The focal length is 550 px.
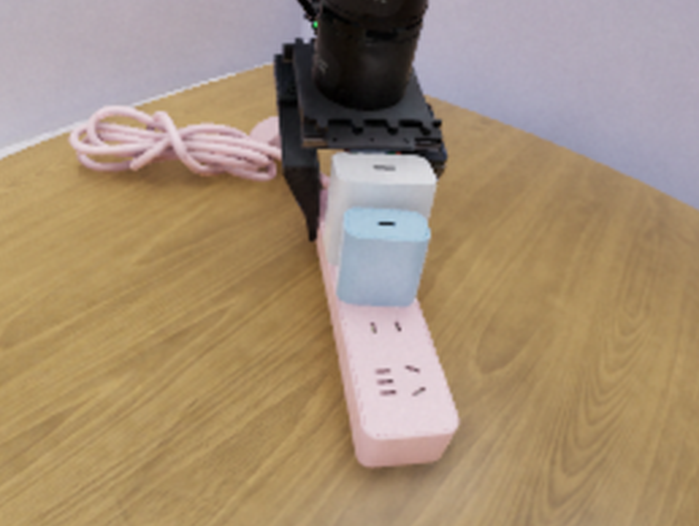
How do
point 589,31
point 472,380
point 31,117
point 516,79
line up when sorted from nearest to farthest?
1. point 472,380
2. point 31,117
3. point 589,31
4. point 516,79

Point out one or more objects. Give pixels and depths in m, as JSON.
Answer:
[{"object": "pink power strip", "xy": [407, 405], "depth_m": 0.236}, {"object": "white plug", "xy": [356, 177], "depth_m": 0.277}, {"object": "blue plug", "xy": [383, 237], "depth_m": 0.261}]

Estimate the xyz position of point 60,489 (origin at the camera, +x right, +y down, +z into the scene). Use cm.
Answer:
(-12.5, 10.3, 20.5)

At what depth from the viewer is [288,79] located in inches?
13.04

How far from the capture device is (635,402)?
29.1 centimetres

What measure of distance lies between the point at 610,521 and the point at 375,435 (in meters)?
0.131

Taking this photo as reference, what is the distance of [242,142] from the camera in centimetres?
41.4

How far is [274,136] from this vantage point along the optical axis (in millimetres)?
423

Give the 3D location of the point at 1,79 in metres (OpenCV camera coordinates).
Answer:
(-0.322, -0.176, 0.420)

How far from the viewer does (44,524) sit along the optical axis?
189 millimetres

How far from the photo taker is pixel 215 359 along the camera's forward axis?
0.282 m

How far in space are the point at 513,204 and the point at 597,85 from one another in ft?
0.749

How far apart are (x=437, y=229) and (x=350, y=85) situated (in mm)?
157

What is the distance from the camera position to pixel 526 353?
0.314 m

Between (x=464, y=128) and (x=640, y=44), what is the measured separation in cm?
22.3

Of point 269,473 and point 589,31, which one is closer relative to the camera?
point 269,473

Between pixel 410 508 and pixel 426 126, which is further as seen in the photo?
pixel 426 126

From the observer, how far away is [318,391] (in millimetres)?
275
